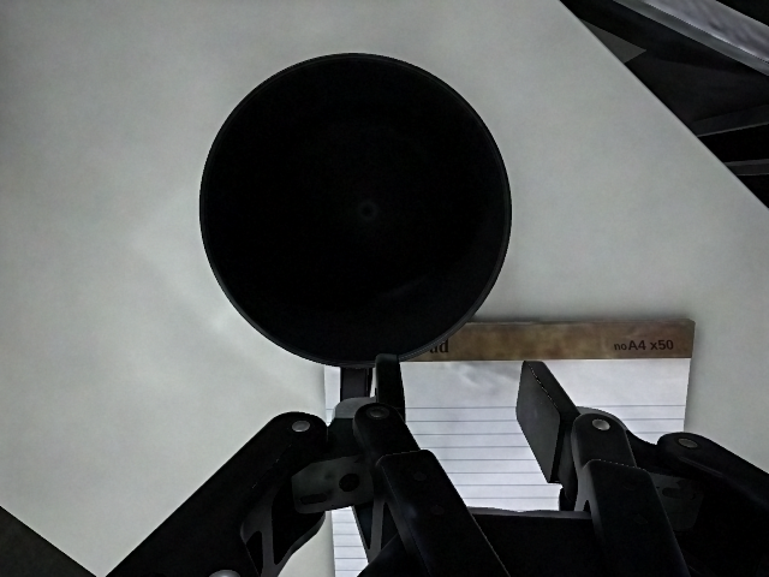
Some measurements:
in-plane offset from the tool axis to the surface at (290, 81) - Left by 2 in and up by 4 in
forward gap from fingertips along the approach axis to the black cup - 5 in
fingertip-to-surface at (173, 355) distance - 8 in
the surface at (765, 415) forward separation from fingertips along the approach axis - 4 in
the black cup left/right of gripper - Left
